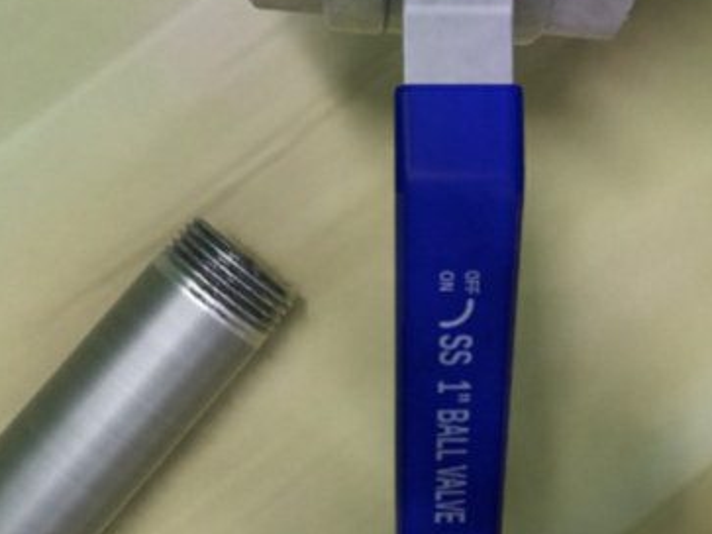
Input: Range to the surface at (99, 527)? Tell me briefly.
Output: Approximately 21.0 centimetres.
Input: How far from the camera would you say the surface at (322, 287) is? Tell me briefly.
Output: Roughly 23.3 centimetres from the viewpoint.
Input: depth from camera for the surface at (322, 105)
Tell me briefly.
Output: Depth: 24.1 centimetres.
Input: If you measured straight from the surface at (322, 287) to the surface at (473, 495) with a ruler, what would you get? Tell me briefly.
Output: About 9.6 centimetres.
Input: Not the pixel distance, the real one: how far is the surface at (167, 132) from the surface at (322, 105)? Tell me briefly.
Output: Estimated: 4.1 centimetres.
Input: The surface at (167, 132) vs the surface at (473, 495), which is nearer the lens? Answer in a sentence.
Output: The surface at (473, 495) sits closer.
